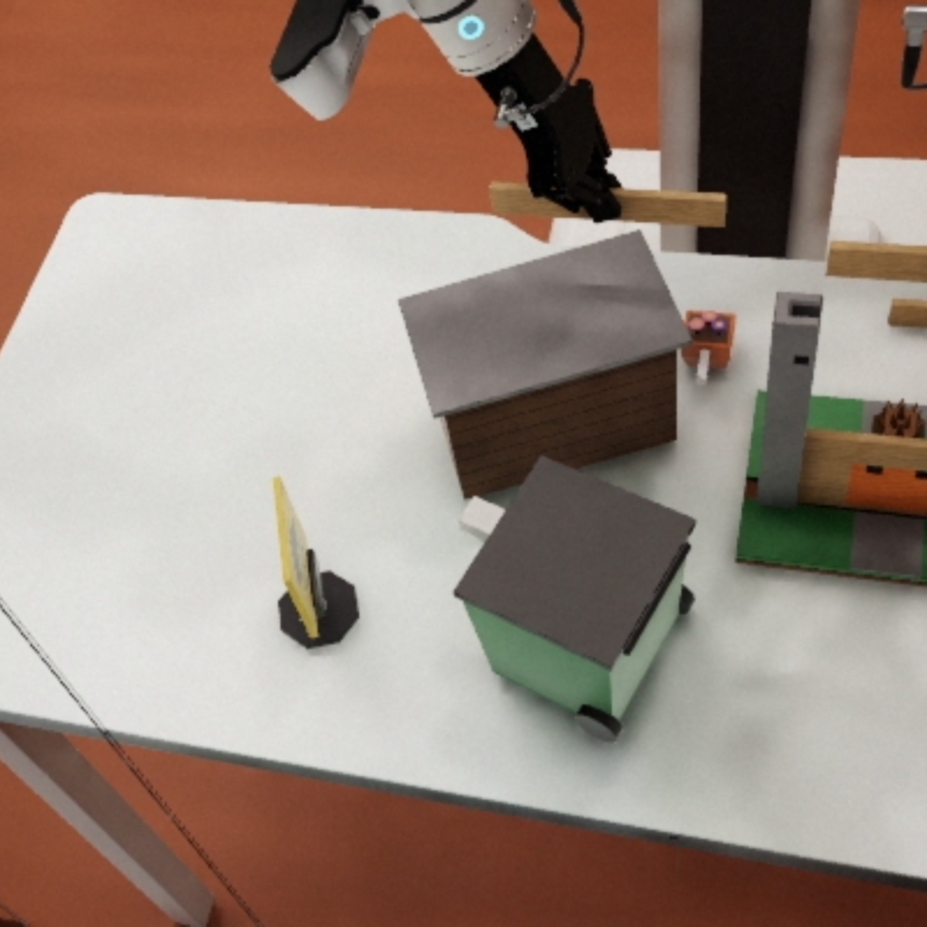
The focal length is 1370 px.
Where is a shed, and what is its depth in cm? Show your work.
Pixel: (610, 316)
Edges: (426, 400), (685, 326)
Size in pixels = sqrt((685 - 426)^2 + (400 - 326)^2) = 269 px
Actual size ≈ 17.6 cm
Depth = focal length * actual size / size in pixels = 1370 * 17.6 / 269 = 89.6 cm
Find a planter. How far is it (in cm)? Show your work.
Pixel: (710, 348)
Edges: (703, 384), (711, 310)
Size in pixels = sqrt((711 - 703)^2 + (384 - 310)^2) = 74 px
Actual size ≈ 5.7 cm
Depth = focal length * actual size / size in pixels = 1370 * 5.7 / 74 = 105.5 cm
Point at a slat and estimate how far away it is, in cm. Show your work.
Pixel: (705, 212)
Edges: (621, 205), (724, 210)
Size in pixels = sqrt((724 - 621)^2 + (210 - 205)^2) = 103 px
Actual size ≈ 6.4 cm
Depth = focal length * actual size / size in pixels = 1370 * 6.4 / 103 = 85.1 cm
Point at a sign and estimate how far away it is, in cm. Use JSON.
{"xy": [295, 559], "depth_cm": 89.0}
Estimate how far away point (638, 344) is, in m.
0.896
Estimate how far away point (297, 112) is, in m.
2.385
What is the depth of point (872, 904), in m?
1.492
